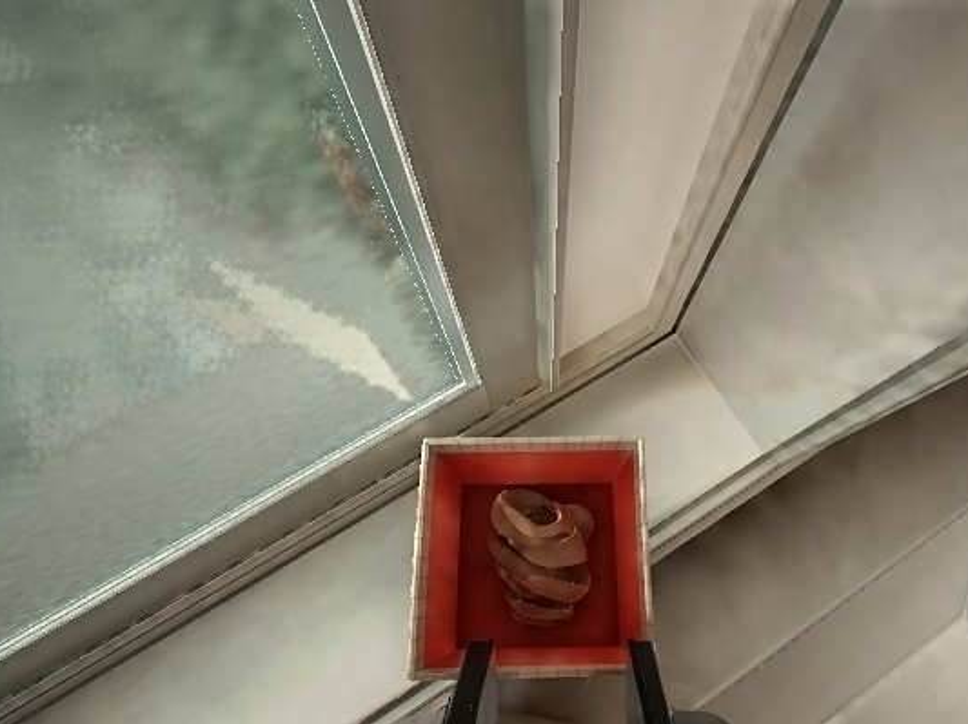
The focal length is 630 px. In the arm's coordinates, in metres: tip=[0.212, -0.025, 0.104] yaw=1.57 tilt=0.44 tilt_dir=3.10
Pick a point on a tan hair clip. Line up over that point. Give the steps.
Tan hair clip: at (545, 528)
Where the gripper would land: (555, 643)
Gap right in the picture ≈ -0.005 m
Gap up in the picture ≈ 0.041 m
Picture right, in the arm's axes = (cos(yaw), sin(yaw)) = (cos(1.57), sin(1.57)) = (0.001, 1.000)
Picture up, in the arm's axes = (-sin(yaw), cos(yaw)) = (-1.000, 0.001)
Move = gap right * picture right + gap up * picture up = -0.005 * (0.001, 1.000) + 0.041 * (-1.000, 0.001) = (-0.041, -0.005) m
Goal = tip + move = (0.212, -0.025) + (-0.041, -0.005) = (0.171, -0.030) m
Length of the move = sqrt((-0.041)^2 + (-0.005)^2) = 0.041 m
Lined up to begin with (within 0.02 m)? 0.041 >= 0.02, so no
